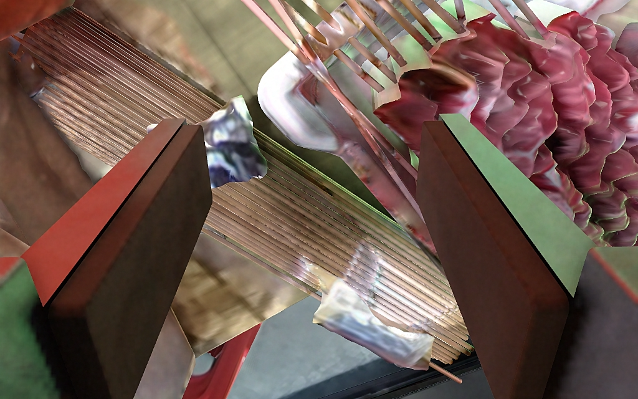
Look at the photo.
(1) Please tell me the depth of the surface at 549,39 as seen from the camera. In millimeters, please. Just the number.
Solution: 182
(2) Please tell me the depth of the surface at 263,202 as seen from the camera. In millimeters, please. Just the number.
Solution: 256
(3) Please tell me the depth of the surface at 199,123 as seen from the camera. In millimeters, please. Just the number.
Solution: 226
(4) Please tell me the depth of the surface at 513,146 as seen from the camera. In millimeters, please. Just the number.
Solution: 187
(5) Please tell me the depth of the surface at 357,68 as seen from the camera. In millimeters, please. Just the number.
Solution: 186
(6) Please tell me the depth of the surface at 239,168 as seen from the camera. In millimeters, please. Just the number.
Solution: 235
